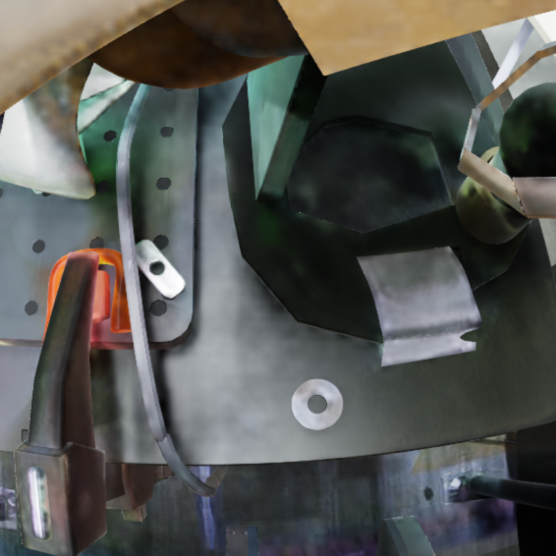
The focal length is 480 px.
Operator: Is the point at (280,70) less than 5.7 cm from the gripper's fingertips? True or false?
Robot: false
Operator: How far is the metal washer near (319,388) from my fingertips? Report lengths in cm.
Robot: 7.5 cm
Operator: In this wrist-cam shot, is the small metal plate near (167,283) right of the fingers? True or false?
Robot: false
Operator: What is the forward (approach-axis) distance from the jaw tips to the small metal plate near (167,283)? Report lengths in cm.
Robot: 7.9 cm
